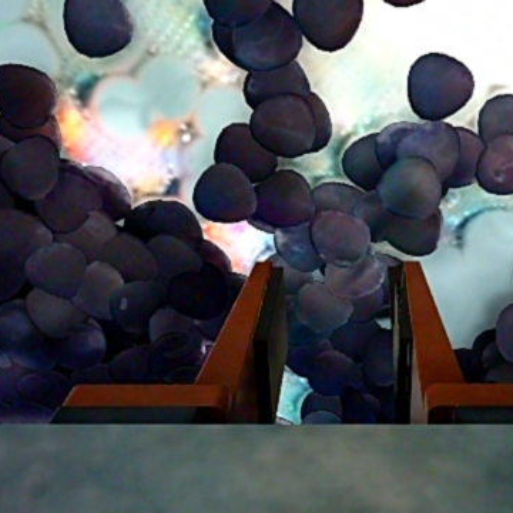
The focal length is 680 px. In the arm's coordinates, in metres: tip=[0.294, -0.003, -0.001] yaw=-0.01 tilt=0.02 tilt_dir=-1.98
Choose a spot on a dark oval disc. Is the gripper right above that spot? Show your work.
Dark oval disc: pixel (67, 252)
Going straight down, the gripper lands at: (342, 243)
Offset right in the image ≈ -0.085 m
Offset up in the image ≈ -0.001 m
Image right, in the arm's axes = (cos(yaw), sin(yaw)) = (cos(-0.01), sin(-0.01)) = (1.000, -0.010)
Image up, in the arm's axes = (-sin(yaw), cos(yaw)) = (0.010, 1.000)
Move = offset right × image right + offset up × image up = -0.085 × (1.000, -0.010) + (-0.001) × (0.010, 1.000) = (-0.085, 0.000) m
Target = tip + move = (0.294, -0.003) + (-0.085, 0.000) = (0.209, -0.003) m
Length of the move = √((-0.085)² + 0.000²) = 0.085 m
Lined up (within 0.02 m)? 0.085 ≥ 0.02, so no
